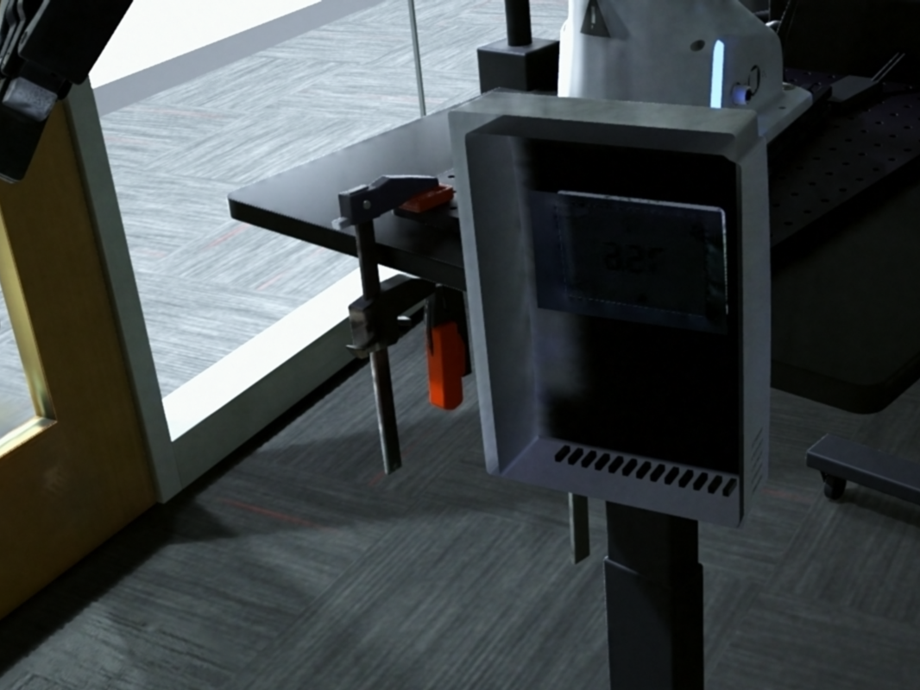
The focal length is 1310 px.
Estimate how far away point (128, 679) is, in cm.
187.4
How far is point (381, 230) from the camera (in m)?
1.001
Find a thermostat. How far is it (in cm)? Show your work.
Pixel: (653, 395)
Opposite edges: (469, 310), (770, 310)
Apparent size = 770 - 469 = 301 px
Physical size ~ 8.8 cm
Depth = focal length * physical size / apparent size = 1310 * 8.8 / 301 = 38.3 cm
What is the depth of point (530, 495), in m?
2.210
